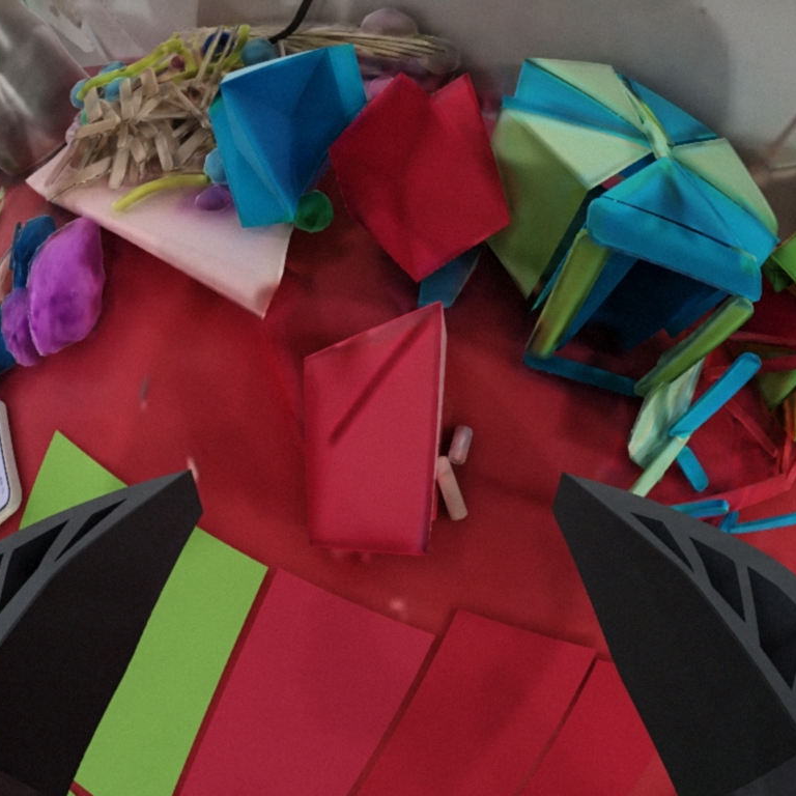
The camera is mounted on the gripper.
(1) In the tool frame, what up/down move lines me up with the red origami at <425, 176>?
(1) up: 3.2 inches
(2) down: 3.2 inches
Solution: (1)
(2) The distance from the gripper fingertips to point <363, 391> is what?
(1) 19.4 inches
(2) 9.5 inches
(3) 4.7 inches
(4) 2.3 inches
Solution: (4)
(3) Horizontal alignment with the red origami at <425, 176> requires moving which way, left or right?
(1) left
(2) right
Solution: (2)
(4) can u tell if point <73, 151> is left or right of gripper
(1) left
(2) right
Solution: (1)
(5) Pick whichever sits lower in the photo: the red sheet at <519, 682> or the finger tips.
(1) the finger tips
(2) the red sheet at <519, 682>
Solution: (2)
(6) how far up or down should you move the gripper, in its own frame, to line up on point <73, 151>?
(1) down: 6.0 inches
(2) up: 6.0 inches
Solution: (2)
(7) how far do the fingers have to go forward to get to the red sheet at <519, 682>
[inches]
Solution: 0.5 inches
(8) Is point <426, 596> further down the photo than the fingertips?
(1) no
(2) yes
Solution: (2)
